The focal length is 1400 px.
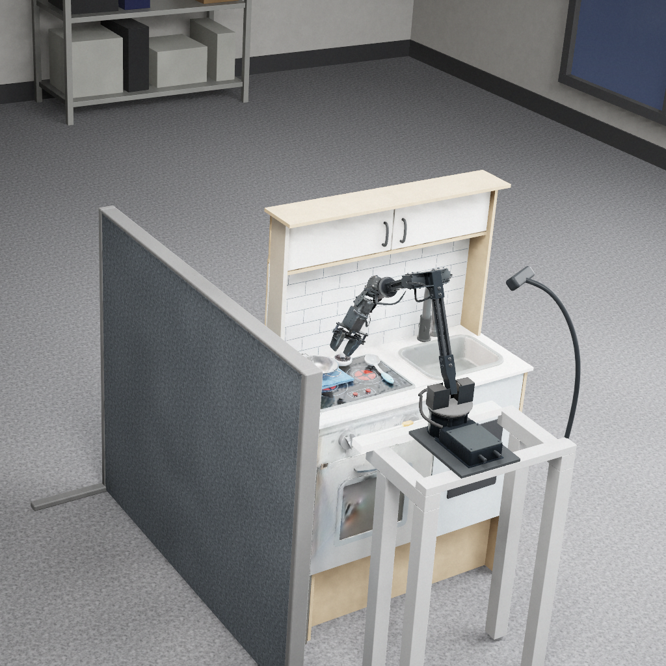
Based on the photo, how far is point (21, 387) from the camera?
459.0 centimetres

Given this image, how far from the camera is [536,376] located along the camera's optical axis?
4877mm

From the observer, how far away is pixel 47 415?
4440 mm

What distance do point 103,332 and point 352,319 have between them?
0.813 meters

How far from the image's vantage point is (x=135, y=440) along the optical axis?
380.1 centimetres

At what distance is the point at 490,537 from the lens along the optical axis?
3.812 meters

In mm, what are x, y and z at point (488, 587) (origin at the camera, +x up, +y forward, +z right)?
(-683, 3770, 418)

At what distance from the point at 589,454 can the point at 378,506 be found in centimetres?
143.5

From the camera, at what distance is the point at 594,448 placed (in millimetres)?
4463

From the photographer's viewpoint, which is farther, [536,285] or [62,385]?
[62,385]

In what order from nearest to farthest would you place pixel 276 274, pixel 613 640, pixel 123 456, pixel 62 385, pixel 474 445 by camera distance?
pixel 474 445 < pixel 276 274 < pixel 613 640 < pixel 123 456 < pixel 62 385

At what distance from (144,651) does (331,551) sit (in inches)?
20.59

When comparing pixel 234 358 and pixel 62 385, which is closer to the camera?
pixel 234 358

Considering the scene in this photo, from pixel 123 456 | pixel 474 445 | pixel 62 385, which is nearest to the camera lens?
pixel 474 445

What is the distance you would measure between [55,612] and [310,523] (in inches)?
33.04

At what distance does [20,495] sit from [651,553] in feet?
5.907

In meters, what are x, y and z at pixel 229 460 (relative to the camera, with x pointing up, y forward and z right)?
(-0.303, 3.331, -0.246)

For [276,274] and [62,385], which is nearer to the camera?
[276,274]

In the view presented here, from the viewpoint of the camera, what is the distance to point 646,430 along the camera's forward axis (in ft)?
15.054

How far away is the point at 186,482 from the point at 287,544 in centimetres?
49.3

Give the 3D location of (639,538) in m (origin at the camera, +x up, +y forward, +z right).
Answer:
(-0.588, 4.025, 0.877)

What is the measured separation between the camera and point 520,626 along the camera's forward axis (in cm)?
363.1

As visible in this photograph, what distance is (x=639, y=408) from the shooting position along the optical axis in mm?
4716
